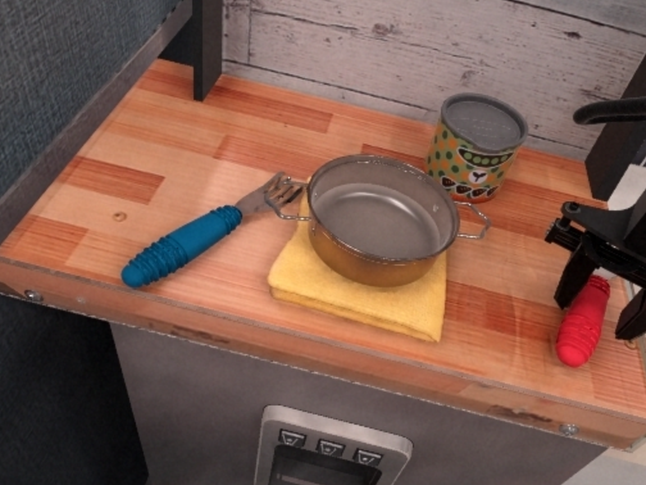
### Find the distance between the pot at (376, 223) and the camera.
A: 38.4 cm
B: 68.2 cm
A

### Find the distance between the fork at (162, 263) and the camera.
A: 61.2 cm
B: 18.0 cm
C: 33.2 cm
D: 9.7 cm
C

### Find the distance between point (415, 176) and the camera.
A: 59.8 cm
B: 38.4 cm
B

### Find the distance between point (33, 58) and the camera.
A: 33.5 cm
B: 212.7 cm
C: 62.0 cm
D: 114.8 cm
A

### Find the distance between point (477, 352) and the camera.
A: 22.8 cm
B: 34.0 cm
B

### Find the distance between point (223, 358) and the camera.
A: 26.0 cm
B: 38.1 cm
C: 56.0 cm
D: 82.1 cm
B

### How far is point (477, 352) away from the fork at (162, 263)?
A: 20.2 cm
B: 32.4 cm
A

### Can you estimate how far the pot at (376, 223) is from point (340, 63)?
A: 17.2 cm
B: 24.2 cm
A

